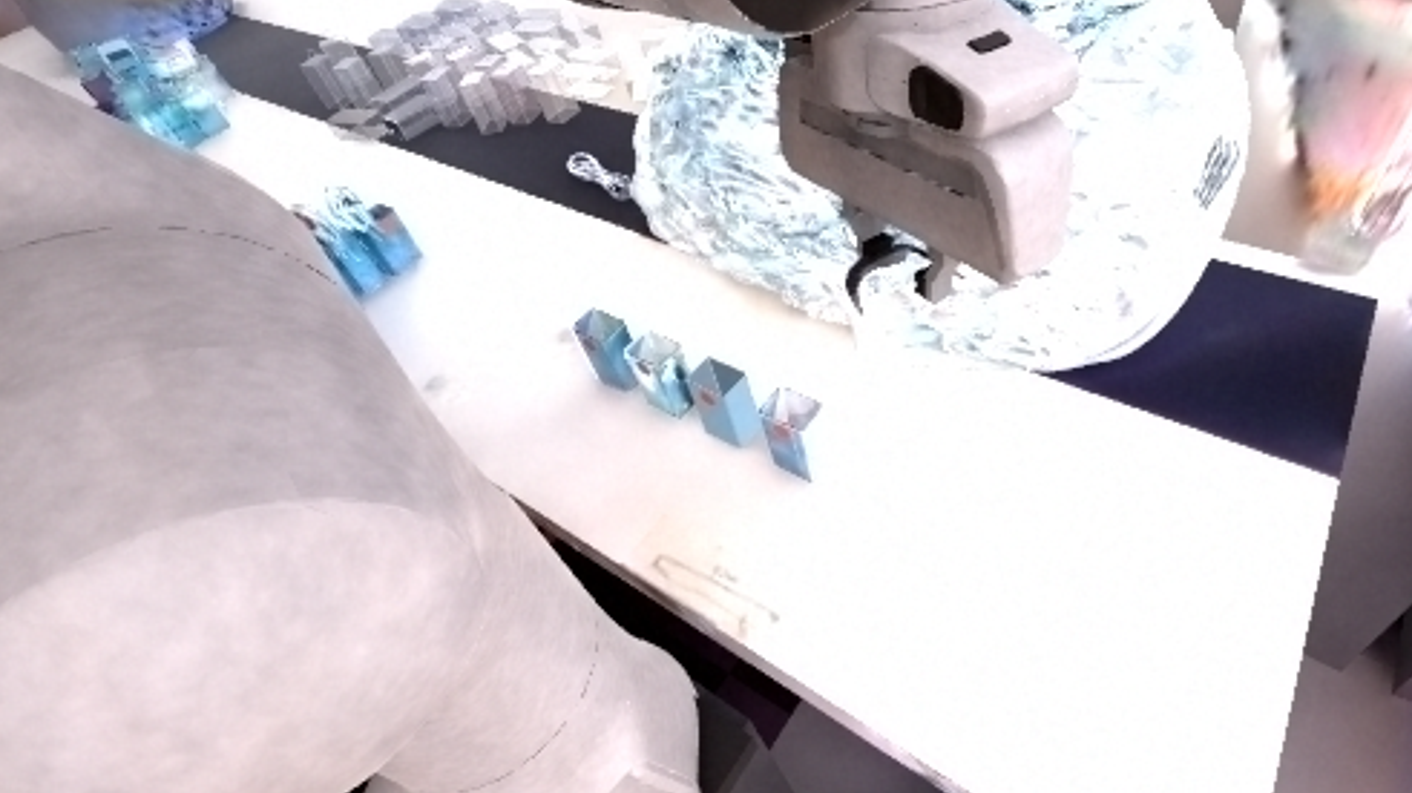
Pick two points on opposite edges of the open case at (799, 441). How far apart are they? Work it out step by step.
Physical span ≈ 7.8 cm
Opposite edges: (784, 388), (812, 482)
Span in the image = √((812 - 784)² + (482 - 388)²) = 98 px
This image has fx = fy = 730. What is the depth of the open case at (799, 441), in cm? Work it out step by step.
Depth = focal length · physical span / span in the image = 730 · 7.8 / 98 = 58.1 cm
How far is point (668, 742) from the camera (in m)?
0.400
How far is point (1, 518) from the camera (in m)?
0.117
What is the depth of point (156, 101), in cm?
113.1
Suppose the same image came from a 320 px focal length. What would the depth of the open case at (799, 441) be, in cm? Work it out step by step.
Depth = focal length · physical span / span in the image = 320 · 7.8 / 98 = 25.5 cm
